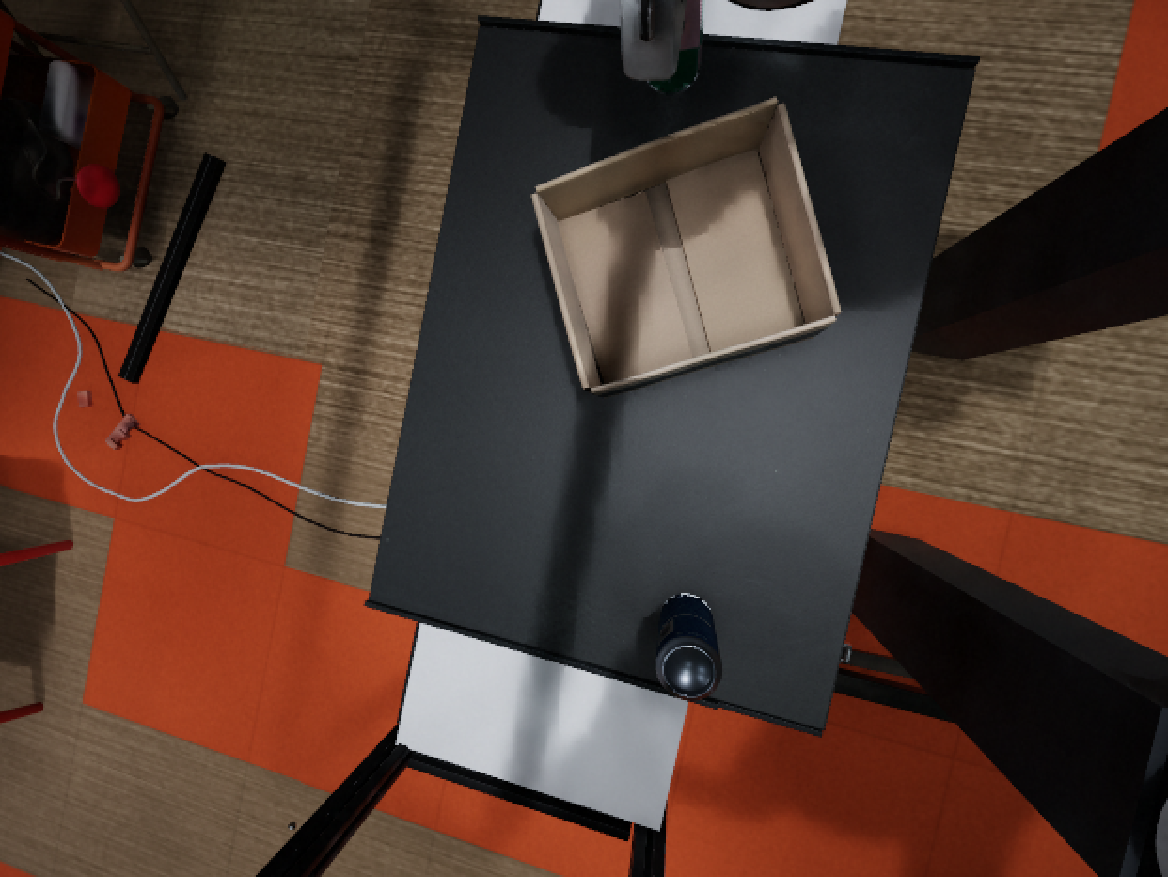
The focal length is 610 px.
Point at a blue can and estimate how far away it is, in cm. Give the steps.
Location: (693, 618)
Opposite edges: (656, 646), (718, 646)
Apparent size = 718 - 656 = 62 px
Actual size ≈ 4.9 cm
Depth = focal length · actual size / apparent size = 610 · 4.9 / 62 = 48.2 cm
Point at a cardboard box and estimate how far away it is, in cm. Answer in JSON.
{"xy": [725, 192], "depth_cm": 59.3}
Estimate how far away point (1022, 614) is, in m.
0.664
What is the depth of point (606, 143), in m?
0.628
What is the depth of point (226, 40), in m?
1.510
